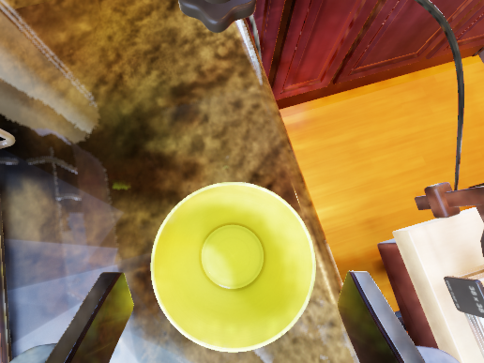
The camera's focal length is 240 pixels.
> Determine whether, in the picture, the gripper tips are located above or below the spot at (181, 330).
above
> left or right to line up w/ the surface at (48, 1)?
left
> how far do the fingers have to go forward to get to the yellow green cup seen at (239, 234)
77 mm
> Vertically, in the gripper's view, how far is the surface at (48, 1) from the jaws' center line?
up: 133 mm
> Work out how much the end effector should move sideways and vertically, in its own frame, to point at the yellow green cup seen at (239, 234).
right: 5 mm and down: 42 mm
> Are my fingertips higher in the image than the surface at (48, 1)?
no
